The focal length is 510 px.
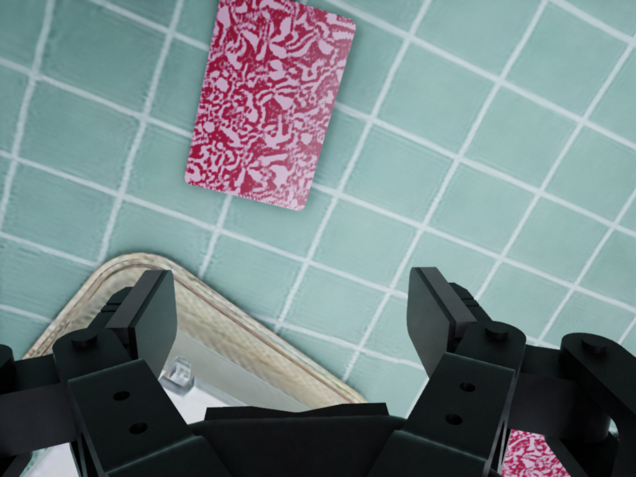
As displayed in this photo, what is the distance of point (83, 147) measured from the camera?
0.227 metres

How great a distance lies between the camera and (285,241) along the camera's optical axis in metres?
0.253

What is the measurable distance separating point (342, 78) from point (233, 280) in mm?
112

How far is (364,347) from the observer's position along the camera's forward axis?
280mm

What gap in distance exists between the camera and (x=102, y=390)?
0.080m

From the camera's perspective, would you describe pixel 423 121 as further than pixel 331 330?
No

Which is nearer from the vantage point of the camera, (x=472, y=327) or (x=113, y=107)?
(x=472, y=327)

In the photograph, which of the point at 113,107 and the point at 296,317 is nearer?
the point at 113,107

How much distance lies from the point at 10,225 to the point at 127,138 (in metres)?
0.070

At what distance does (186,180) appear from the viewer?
0.764 ft

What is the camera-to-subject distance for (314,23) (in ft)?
0.701

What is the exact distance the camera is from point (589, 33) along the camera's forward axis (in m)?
0.226

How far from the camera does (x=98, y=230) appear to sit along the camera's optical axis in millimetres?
242

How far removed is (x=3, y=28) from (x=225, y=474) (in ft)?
0.722

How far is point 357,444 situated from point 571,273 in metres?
0.236

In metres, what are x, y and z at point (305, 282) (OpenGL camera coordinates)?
(-0.006, -0.023, -0.262)

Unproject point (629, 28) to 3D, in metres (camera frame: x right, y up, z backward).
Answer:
(0.138, 0.093, -0.226)
